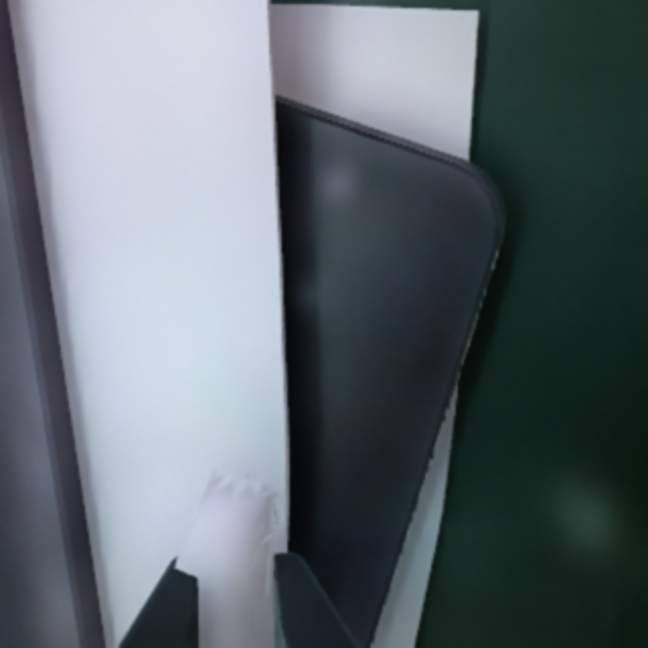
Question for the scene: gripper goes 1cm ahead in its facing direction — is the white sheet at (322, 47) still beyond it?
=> Yes
